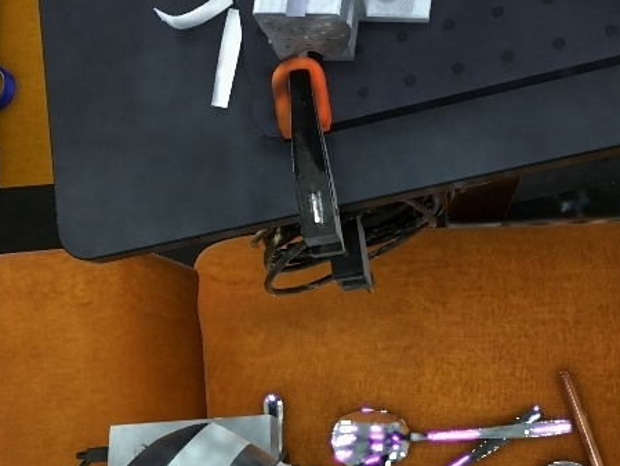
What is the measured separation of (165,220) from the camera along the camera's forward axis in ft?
1.145

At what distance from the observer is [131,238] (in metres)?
0.352

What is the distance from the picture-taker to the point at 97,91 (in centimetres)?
37.8

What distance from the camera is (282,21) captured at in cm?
29.8

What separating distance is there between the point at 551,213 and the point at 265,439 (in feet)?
2.347

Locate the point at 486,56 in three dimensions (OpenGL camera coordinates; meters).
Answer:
(0.093, 0.092, -0.311)

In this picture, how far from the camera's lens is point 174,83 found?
36.6 centimetres

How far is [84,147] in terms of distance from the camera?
1.222 feet

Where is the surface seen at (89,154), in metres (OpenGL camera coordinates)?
(-0.138, 0.048, -0.371)

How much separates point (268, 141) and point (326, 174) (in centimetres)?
6.9

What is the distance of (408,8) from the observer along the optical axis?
0.318 m

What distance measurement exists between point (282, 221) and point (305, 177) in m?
0.057

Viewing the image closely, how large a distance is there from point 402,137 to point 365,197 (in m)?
0.039

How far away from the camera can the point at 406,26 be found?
1.066 feet

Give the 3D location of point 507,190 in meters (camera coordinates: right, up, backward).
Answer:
(0.218, 0.046, -0.636)

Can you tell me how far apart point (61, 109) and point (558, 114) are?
0.300 m

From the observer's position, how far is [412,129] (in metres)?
0.325
